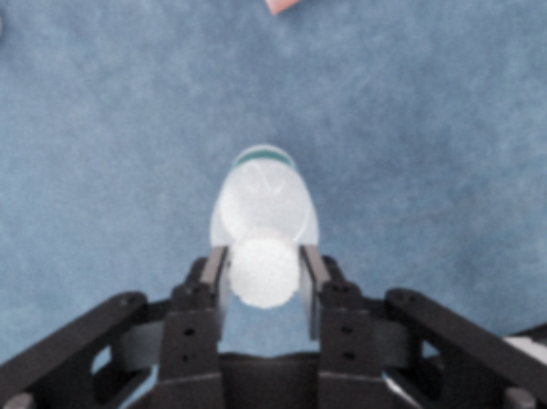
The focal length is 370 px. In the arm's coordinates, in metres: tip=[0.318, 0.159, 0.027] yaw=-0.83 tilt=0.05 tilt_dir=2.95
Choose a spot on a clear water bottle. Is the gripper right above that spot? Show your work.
Clear water bottle: pixel (247, 203)
Going straight down, the gripper lands at: (268, 207)
Gap right in the picture ≈ -0.009 m
Gap up in the picture ≈ 0.023 m
Picture right, in the arm's axes = (cos(yaw), sin(yaw)) = (cos(-0.83), sin(-0.83)) = (0.675, -0.738)
Picture up, in the arm's axes = (-sin(yaw), cos(yaw)) = (0.738, 0.675)
Move = gap right * picture right + gap up * picture up = -0.009 * (0.675, -0.738) + 0.023 * (0.738, 0.675) = (0.011, 0.022) m
New position = tip + move = (0.318, 0.159) + (0.011, 0.022) = (0.329, 0.181) m
Length of the move = sqrt(0.011^2 + 0.022^2) = 0.025 m
Lined up (within 0.02 m)? 0.025 >= 0.02, so no
